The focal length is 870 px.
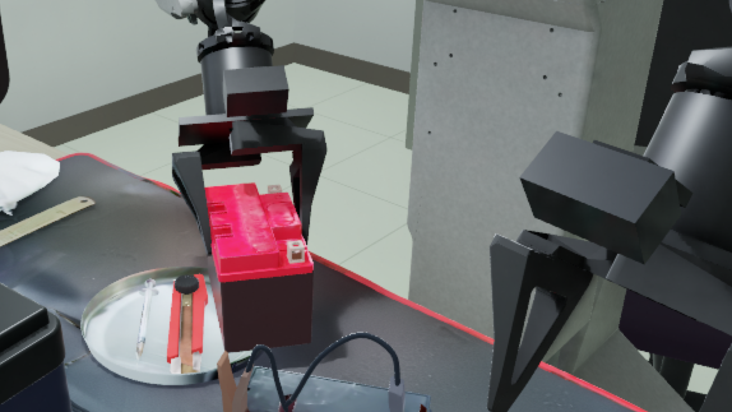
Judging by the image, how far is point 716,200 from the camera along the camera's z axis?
345 mm

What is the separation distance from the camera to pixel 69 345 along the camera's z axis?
675 millimetres

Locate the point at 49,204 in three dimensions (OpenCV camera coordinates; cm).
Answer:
(-33.7, -0.1, 88.6)

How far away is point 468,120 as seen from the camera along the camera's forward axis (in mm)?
906

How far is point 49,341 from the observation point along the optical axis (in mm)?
370

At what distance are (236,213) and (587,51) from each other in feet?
1.179

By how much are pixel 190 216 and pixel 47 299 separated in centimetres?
19.1

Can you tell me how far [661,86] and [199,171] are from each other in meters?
1.243

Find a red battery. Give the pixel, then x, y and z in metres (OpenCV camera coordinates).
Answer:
(245, 315), at (-0.089, 0.080, 0.630)

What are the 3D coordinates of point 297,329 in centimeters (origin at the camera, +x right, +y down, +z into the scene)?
(-5.2, 9.3, 64.9)

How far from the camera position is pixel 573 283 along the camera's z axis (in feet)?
1.349

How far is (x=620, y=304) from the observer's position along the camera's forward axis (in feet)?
4.277

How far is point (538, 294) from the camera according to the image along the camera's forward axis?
420 mm

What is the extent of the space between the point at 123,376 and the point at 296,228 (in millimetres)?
175

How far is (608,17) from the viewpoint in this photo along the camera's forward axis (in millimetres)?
804
